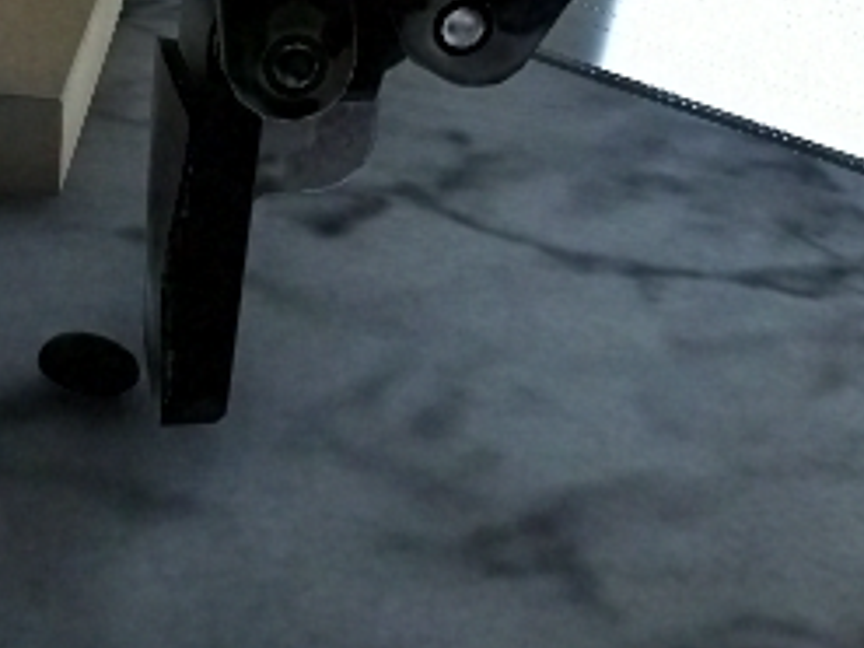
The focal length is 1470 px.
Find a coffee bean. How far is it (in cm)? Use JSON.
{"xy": [85, 373], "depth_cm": 15.7}
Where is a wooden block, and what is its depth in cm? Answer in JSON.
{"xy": [47, 47], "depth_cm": 20.6}
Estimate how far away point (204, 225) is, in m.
0.141
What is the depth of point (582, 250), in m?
0.213
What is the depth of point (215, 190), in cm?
14.0
